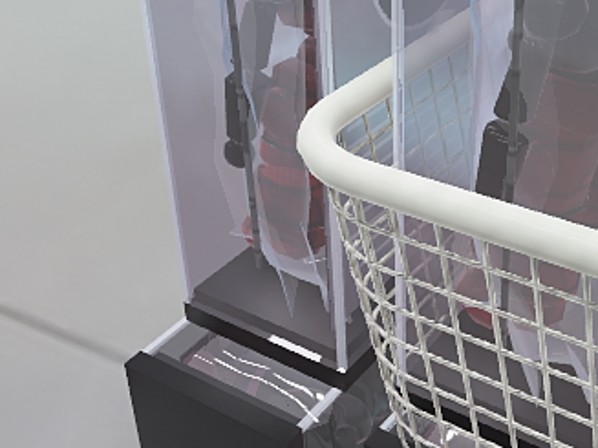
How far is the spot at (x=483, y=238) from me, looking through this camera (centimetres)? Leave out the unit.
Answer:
12.9
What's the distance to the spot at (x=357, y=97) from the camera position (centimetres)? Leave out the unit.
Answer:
16.1
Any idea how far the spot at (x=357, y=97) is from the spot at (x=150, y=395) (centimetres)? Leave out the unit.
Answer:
9.3
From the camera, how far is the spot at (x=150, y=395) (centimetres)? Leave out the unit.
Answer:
21.8
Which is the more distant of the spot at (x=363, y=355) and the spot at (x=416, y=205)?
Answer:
spot at (x=363, y=355)
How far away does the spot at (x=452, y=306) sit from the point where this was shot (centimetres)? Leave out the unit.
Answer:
14.5
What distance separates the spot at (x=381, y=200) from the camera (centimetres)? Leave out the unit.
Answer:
13.7
